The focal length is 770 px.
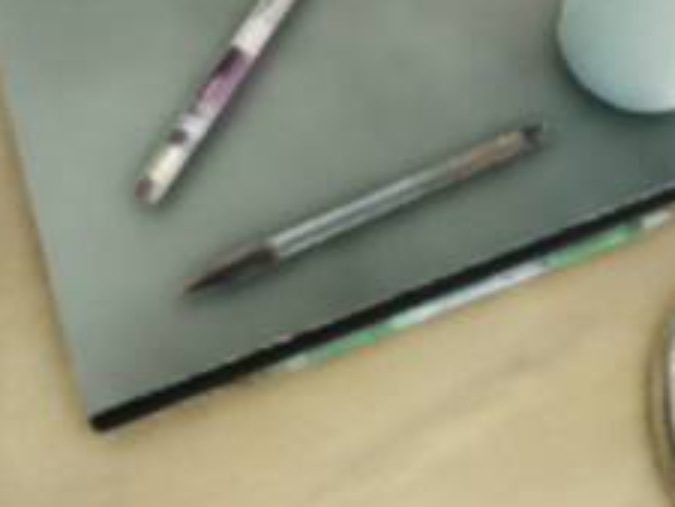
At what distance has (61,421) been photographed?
29.2 cm

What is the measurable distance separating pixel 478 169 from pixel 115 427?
0.151 m

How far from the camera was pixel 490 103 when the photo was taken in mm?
306

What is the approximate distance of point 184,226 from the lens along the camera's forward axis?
0.291 m

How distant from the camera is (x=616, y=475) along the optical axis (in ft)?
0.911

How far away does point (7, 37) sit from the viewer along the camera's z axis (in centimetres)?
31.8

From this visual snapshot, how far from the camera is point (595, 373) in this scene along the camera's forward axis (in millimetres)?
290

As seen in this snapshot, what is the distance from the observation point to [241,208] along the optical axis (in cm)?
29.3

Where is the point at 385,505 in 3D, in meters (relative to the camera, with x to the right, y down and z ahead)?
(0.020, 0.084, 0.279)

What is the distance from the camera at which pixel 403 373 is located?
0.960 ft

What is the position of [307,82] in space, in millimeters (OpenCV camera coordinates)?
(-9, -69, 310)

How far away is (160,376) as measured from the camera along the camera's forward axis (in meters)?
0.275

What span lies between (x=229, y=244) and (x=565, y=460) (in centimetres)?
14.4

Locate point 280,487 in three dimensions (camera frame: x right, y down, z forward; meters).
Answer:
(-0.015, 0.077, 0.282)
